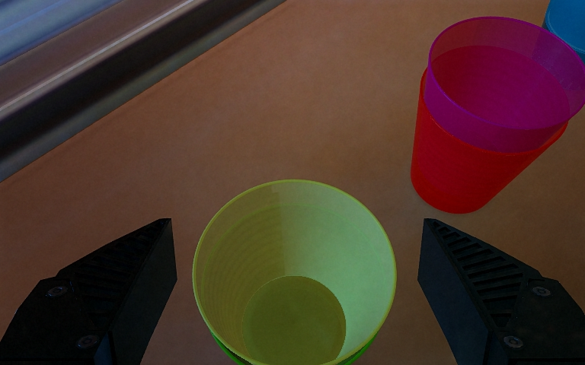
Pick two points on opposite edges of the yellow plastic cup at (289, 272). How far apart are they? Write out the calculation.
Real size ≈ 7.9 cm
Edge pixels: (192, 272), (396, 272)
Size in pixels = 396 − 192 = 204 px
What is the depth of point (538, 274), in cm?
14.7
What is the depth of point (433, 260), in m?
0.172
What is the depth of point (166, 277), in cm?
17.7
